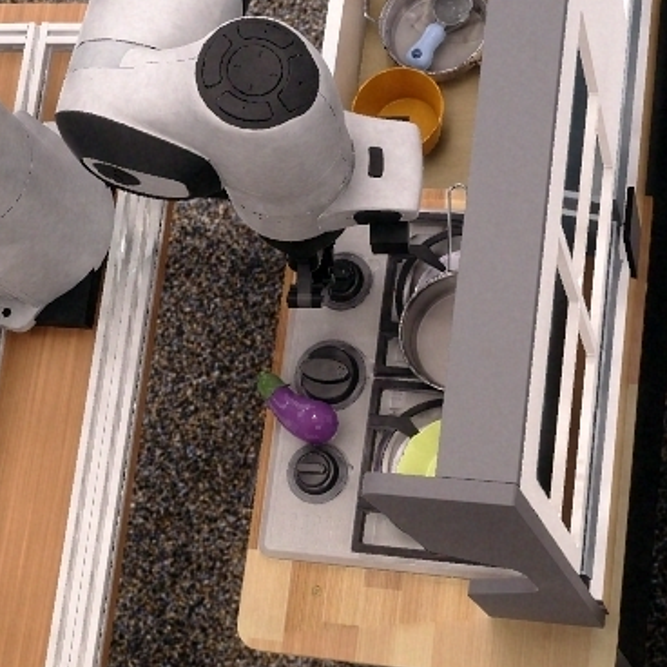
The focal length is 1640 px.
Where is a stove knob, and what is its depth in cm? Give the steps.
Location: (341, 374)
Edges: (299, 375), (358, 375)
Size in pixels = 358 - 299 = 59 px
Actual size ≈ 4.7 cm
Depth = focal length × actual size / size in pixels = 1640 × 4.7 / 59 = 130.6 cm
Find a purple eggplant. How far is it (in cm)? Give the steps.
Location: (319, 419)
Edges: (259, 390), (336, 434)
Size in pixels = √((336 - 259)² + (434 - 390)²) = 89 px
Actual size ≈ 7.3 cm
Depth = focal length × actual size / size in pixels = 1640 × 7.3 / 89 = 134.5 cm
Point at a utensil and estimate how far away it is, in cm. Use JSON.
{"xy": [450, 4], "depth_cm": 147.7}
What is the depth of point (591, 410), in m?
1.022
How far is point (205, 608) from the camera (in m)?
1.848
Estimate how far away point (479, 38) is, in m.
1.467
